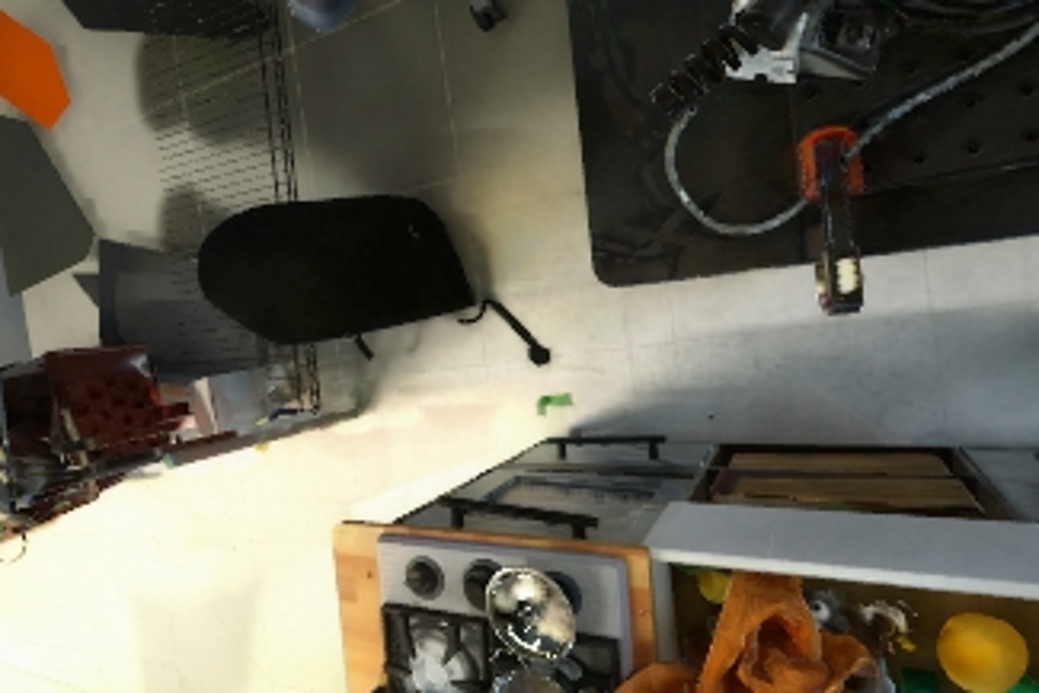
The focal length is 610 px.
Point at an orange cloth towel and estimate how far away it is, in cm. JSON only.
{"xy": [804, 672], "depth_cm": 51.3}
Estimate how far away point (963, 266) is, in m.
0.93
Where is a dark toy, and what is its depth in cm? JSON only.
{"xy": [887, 624], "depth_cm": 55.3}
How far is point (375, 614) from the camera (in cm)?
74.0
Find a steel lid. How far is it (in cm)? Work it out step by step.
Pixel: (519, 605)
Opposite edges: (492, 575), (568, 650)
Size in pixels = sqrt((568 - 492)^2 + (650 - 575)^2) = 107 px
Real size ≈ 10.0 cm
Distance = focal length * real size / size in pixels = 610 * 10.0 / 107 = 57.0 cm
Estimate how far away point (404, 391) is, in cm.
139.8
